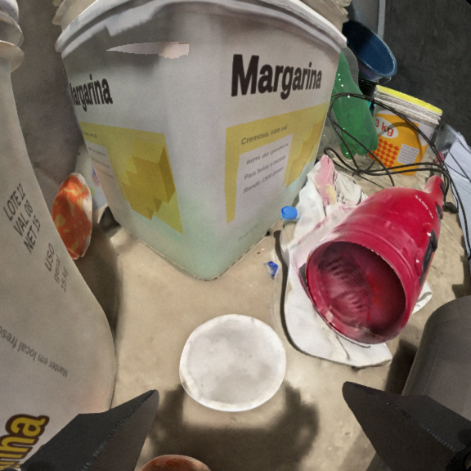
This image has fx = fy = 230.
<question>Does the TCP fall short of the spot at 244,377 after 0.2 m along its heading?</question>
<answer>no</answer>
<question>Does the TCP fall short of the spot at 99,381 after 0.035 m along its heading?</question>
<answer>yes</answer>
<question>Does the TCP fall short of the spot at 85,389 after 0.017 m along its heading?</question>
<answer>yes</answer>
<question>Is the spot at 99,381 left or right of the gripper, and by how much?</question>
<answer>left 0.11 m</answer>
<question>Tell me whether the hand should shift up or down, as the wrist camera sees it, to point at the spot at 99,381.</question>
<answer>down</answer>
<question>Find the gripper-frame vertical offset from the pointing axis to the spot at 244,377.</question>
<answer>down 0.04 m</answer>
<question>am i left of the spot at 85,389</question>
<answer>no</answer>
